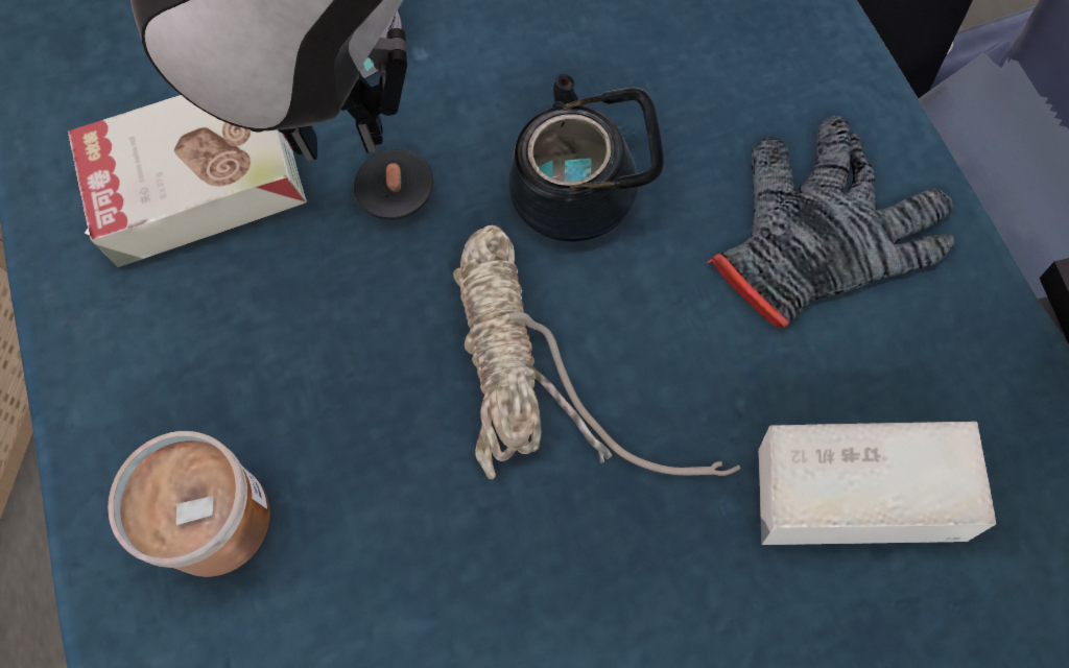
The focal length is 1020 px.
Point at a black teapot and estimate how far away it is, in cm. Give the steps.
Position in the image: (539, 146)
Edges: (572, 242), (600, 96)
Size in pixels = sqrt((600 - 572)^2 + (242 - 96)^2) = 149 px
True size: about 10.8 cm
Depth = focal length * true size / size in pixels = 1020 * 10.8 / 149 = 73.9 cm
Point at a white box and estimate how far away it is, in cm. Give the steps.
Position in the image: (822, 474)
Edges: (760, 485), (988, 481)
Size in pixels = sqrt((988 - 760)^2 + (485 - 481)^2) = 228 px
True size: about 13.6 cm
Depth = focal length * true size / size in pixels = 1020 * 13.6 / 228 = 60.8 cm
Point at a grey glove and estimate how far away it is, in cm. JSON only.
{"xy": [805, 251], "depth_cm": 73.2}
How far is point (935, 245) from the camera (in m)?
0.730
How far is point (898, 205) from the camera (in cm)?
74.5
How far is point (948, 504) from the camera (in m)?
0.616
